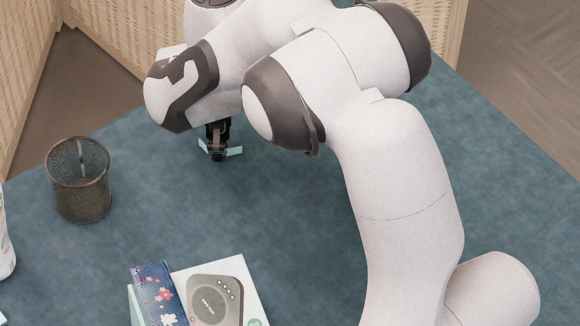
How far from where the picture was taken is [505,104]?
11.540ft

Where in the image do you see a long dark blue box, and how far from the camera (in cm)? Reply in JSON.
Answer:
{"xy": [157, 303], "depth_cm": 216.2}

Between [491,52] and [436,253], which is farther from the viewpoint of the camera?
[491,52]

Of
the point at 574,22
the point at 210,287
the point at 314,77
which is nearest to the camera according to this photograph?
the point at 314,77

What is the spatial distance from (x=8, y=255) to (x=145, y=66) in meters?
1.196

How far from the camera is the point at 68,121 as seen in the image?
346.7 cm

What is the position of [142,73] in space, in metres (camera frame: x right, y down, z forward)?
(-0.308, -0.186, 3.479)

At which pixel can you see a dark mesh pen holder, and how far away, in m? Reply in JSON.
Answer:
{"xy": [77, 195], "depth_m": 2.430}

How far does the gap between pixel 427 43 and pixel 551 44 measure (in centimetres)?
185.7

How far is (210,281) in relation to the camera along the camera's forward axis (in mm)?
2226

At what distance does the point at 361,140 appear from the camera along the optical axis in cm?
174.7

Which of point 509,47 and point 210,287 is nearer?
point 210,287

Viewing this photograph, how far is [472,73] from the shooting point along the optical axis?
11.703 ft

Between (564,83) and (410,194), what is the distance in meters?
1.866

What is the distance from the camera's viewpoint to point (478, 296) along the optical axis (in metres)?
1.874

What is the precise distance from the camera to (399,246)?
1.788m

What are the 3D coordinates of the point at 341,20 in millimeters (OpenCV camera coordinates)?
(56, -156, 1817)

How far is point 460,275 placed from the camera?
1.898 m

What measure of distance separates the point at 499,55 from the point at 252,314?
61.20 inches
